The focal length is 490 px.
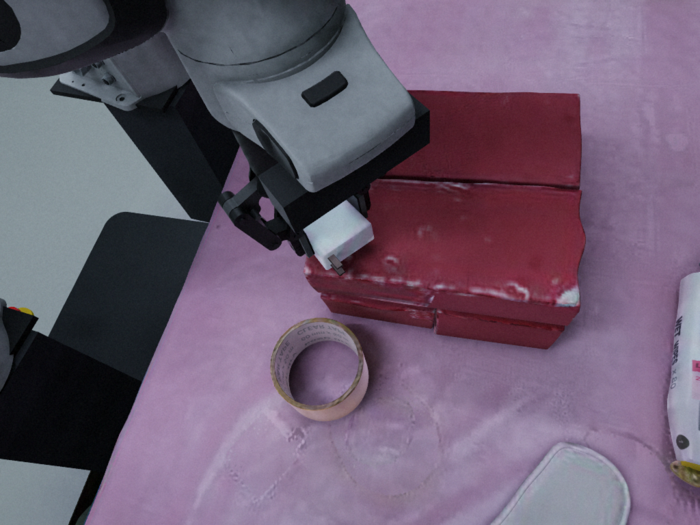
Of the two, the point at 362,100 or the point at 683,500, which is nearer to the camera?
the point at 362,100

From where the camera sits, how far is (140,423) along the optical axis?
50.4 centimetres

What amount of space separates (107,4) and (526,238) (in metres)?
0.356

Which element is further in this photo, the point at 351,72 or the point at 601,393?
the point at 601,393

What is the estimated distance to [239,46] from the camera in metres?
0.206

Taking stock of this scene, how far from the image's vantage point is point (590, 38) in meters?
0.679

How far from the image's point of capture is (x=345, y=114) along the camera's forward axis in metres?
0.218

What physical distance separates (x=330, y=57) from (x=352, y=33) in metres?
0.017

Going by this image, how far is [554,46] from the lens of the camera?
0.680 m

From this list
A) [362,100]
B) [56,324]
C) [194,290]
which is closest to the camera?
[362,100]

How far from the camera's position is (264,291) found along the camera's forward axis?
1.828ft

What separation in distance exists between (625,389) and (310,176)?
0.409 m

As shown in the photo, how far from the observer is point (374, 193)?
47.4 centimetres

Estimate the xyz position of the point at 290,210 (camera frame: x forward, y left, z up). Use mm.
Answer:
(238, 29, 25)

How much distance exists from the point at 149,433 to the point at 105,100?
502 millimetres

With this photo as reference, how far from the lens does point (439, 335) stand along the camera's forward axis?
51.0 cm

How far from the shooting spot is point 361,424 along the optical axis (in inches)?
18.81

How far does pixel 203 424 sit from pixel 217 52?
15.53 inches

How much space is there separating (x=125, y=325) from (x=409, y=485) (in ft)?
3.136

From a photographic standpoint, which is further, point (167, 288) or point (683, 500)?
point (167, 288)

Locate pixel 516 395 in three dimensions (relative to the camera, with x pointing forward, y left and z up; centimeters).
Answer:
(47.4, -16.2, -13.0)

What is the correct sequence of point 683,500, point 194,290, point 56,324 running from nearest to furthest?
point 683,500, point 194,290, point 56,324

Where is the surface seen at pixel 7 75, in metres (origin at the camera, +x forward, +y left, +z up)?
(0.196, 0.138, 0.075)
